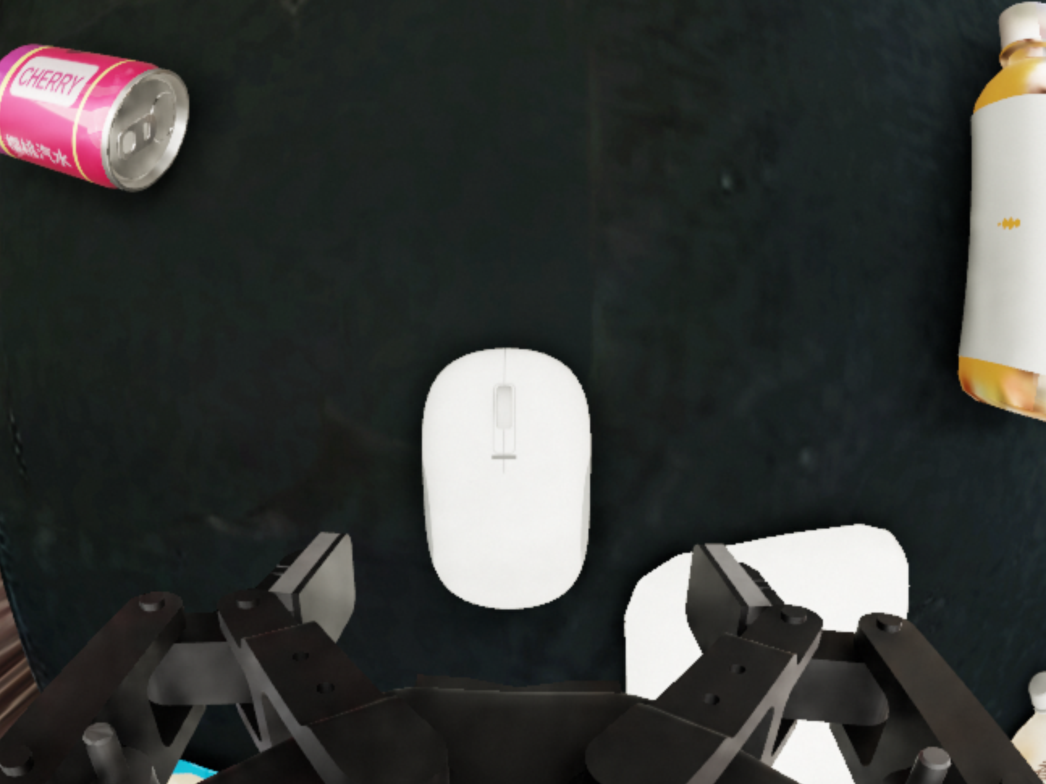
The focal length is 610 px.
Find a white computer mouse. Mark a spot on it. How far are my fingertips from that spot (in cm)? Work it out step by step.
Where the fingertips would meet: pixel (521, 567), depth ≈ 15.3 cm
White computer mouse: pixel (498, 514), depth ≈ 19.9 cm
Ahead = object depth − fingertip depth = 19.9 − 15.3 = 4.6 cm
Right of the fingertips ≈ -0.8 cm
Down from the fingertips ≈ -0.7 cm
Distance = √(ahead² + right² + down²) = √(4.6² + (-0.8)² + (-0.7)²) = 4.7 cm
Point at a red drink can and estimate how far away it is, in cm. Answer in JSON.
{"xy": [60, 105], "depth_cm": 15.4}
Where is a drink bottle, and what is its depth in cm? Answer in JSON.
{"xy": [1040, 273], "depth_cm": 16.0}
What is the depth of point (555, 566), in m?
0.209
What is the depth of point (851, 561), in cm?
22.2
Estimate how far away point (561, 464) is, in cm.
20.1
